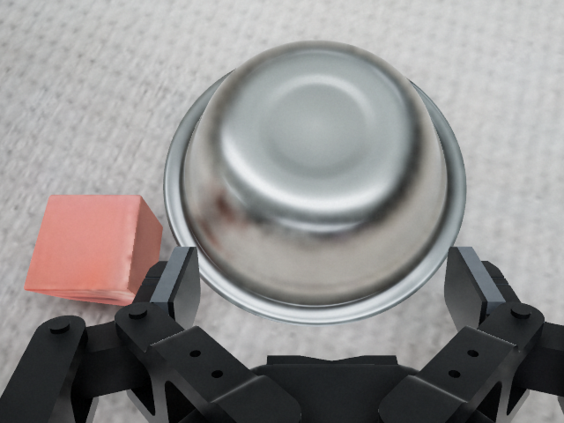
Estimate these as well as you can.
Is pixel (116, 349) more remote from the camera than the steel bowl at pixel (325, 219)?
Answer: No
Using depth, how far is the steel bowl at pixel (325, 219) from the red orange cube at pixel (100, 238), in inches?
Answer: 3.2
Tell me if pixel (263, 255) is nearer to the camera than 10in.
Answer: Yes
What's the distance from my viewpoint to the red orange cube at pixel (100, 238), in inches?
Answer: 8.0
